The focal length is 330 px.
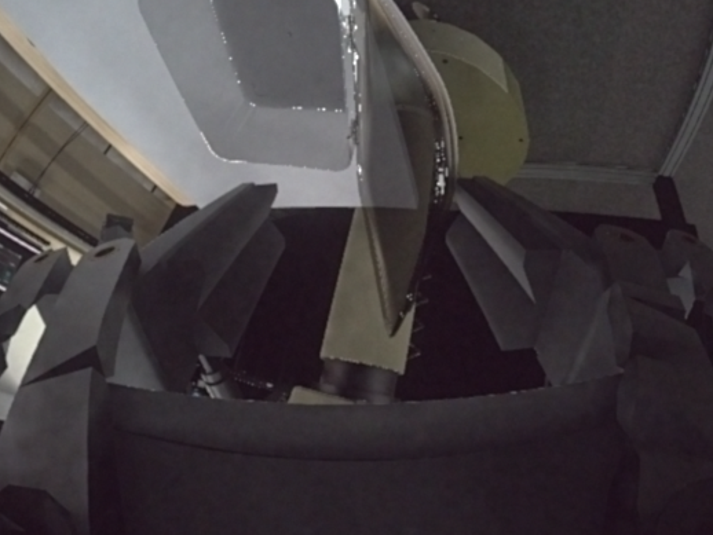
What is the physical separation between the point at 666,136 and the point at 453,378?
1.345m

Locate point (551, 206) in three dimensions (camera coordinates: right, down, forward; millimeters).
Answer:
(958, -302, 1419)

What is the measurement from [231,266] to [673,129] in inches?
58.65

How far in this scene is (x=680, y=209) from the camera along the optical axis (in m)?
0.841

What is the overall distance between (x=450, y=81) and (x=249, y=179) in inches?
19.07

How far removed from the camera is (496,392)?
1.187 metres

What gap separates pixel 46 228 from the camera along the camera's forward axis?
1028 millimetres

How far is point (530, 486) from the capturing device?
0.016 meters

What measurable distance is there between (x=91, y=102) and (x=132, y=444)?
65.7 centimetres

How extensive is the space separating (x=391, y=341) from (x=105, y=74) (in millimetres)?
643

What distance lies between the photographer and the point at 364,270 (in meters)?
0.589

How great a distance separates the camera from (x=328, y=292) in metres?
1.692

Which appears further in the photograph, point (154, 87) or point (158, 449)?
point (154, 87)

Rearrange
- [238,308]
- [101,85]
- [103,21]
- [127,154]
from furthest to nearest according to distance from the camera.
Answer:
[127,154] > [101,85] > [103,21] > [238,308]

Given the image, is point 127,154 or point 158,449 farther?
point 127,154

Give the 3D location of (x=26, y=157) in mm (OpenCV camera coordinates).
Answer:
(-1477, -499, 895)

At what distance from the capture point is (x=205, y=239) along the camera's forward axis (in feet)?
0.192

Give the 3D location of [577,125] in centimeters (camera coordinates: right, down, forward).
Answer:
(81.2, -52.7, 95.4)

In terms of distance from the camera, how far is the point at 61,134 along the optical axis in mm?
1039

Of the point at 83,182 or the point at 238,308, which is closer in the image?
the point at 238,308

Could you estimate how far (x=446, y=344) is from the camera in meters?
1.386

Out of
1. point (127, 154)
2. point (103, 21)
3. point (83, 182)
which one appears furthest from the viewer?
point (83, 182)

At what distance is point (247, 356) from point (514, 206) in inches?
72.89
